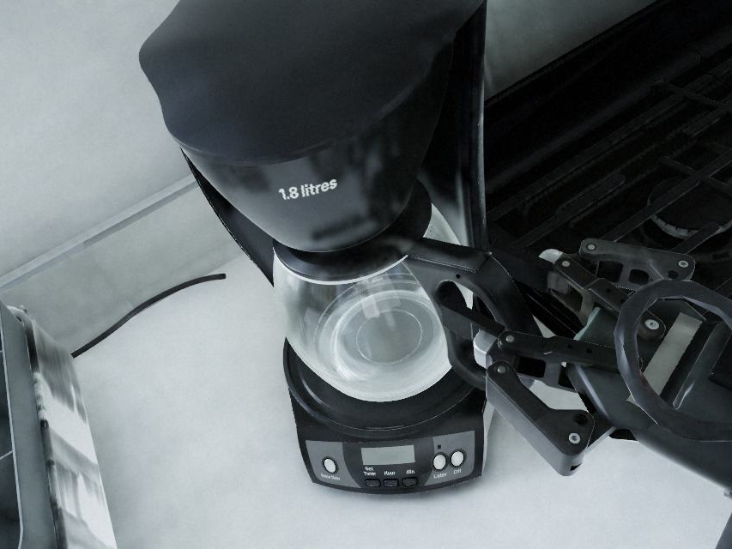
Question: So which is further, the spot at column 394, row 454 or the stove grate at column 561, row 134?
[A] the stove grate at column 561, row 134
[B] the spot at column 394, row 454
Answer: [A]

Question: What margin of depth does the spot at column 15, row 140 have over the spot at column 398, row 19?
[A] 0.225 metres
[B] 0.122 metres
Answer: [A]

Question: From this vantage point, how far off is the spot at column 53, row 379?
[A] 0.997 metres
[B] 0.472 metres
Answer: [B]

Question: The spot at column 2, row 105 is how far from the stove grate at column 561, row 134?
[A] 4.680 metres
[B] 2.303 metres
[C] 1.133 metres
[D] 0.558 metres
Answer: [D]

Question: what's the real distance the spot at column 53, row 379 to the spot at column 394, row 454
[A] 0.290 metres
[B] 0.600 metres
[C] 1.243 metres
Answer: [A]

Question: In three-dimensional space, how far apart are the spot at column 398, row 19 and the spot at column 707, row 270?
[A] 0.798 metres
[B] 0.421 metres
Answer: [B]

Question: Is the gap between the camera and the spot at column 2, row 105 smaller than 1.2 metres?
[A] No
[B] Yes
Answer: [B]

